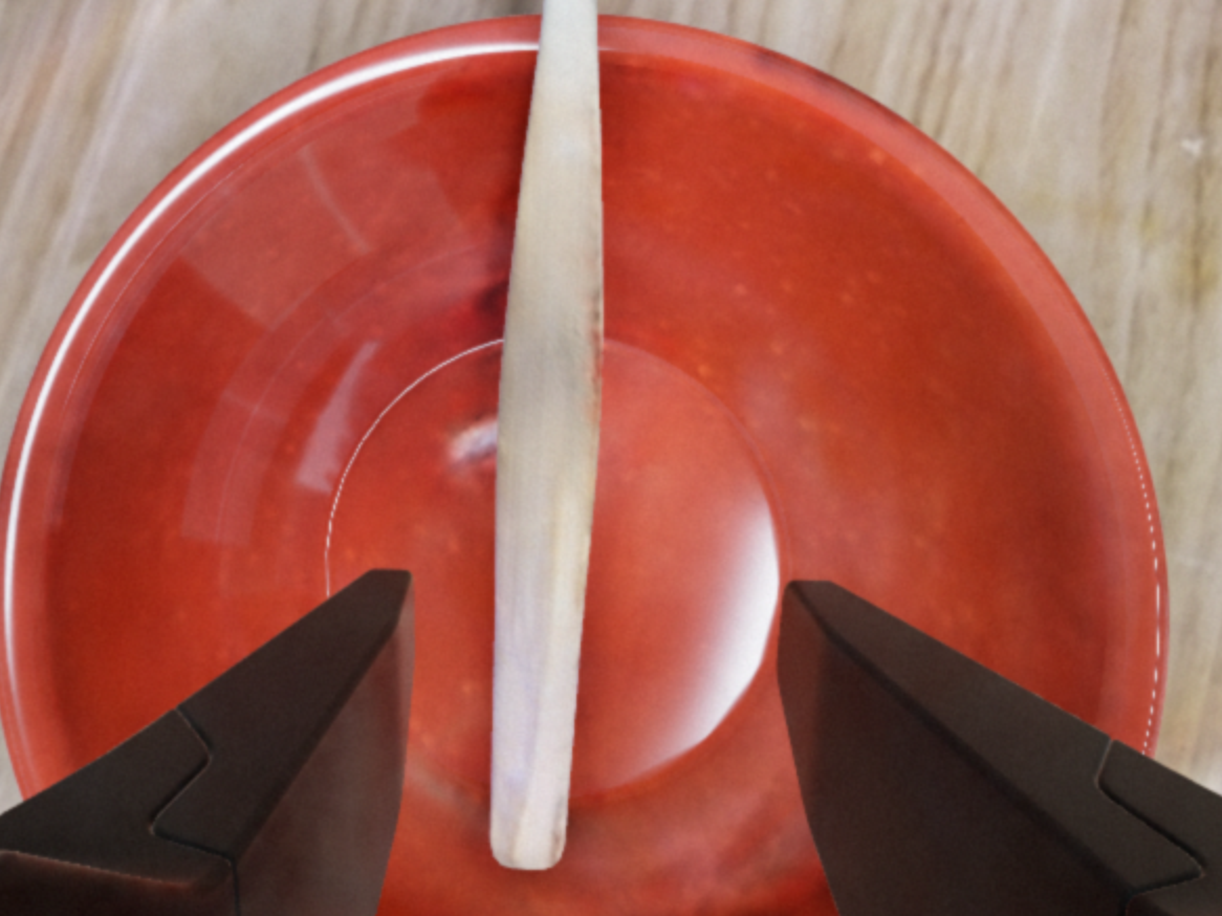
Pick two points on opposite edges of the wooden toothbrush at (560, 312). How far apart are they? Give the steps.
Physical size ~ 1.5 cm
Edge pixels: (507, 309), (603, 315)
Size in the image = sqrt((603 - 507)**2 + (315 - 309)**2) = 96 px
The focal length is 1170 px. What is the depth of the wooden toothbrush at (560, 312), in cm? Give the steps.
Distance = focal length * physical size / size in the image = 1170 * 1.5 / 96 = 18.3 cm
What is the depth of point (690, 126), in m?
0.185
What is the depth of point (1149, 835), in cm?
6.2
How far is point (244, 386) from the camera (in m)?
0.206
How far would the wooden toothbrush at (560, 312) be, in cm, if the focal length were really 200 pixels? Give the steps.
Distance = focal length * physical size / size in the image = 200 * 1.5 / 96 = 3.1 cm
